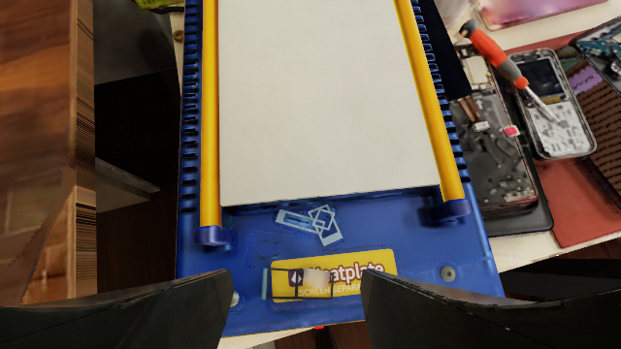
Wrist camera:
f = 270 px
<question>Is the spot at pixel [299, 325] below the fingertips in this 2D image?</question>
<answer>Yes.</answer>
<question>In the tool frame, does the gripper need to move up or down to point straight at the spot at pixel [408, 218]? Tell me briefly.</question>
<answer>Shift down.</answer>
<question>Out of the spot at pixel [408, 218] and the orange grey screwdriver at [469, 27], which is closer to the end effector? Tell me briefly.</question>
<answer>That would be the spot at pixel [408, 218].</answer>
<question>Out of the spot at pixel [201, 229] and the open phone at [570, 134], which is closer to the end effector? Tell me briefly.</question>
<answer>That would be the spot at pixel [201, 229].</answer>
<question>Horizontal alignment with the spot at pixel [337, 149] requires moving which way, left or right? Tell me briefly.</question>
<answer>Looks like right.</answer>
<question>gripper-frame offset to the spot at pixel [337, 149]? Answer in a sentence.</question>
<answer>Move 20 mm to the right, 24 mm up and 57 mm forward.</answer>
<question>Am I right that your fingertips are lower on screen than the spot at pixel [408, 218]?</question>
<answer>Yes.</answer>
